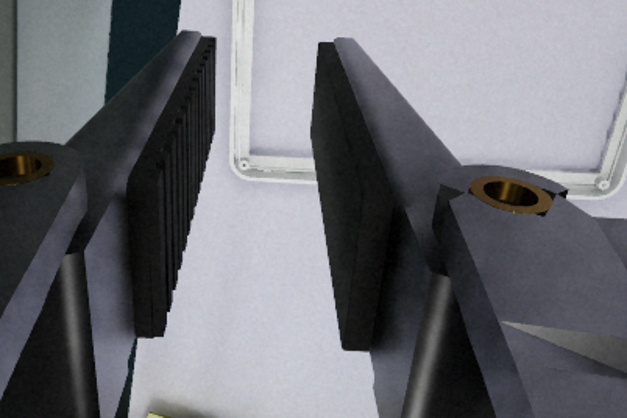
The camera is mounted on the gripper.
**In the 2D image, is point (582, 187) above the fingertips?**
No.

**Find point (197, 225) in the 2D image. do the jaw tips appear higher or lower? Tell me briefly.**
The jaw tips are higher in the 2D image.

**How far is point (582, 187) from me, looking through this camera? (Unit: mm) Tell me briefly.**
From the lens, point (582, 187) is about 253 millimeters away.

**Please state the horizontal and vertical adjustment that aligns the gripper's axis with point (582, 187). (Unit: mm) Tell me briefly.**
You'd move 141 millimeters right and 84 millimeters down.

